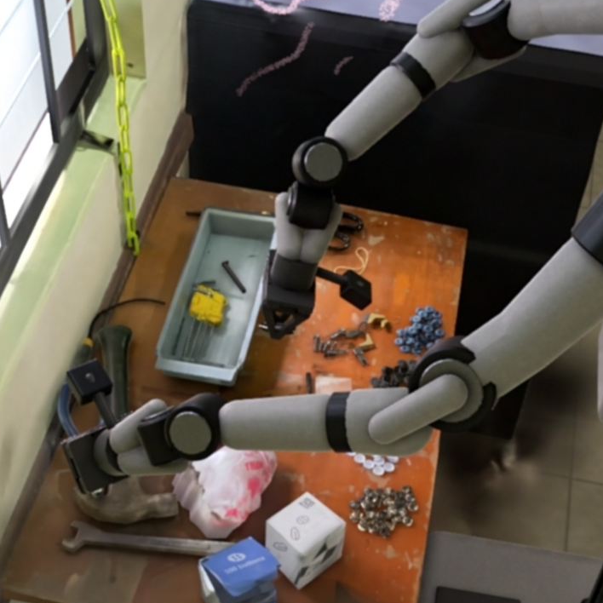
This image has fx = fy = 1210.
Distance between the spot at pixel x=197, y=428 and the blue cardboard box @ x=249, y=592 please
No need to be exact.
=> Approximately 1 foot.
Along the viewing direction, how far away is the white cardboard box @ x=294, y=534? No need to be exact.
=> Approximately 5 feet.
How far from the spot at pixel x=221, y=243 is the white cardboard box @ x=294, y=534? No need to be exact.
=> Approximately 2 feet.
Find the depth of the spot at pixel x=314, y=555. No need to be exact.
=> Approximately 5 feet.
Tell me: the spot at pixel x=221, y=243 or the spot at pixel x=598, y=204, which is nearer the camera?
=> The spot at pixel x=598, y=204.
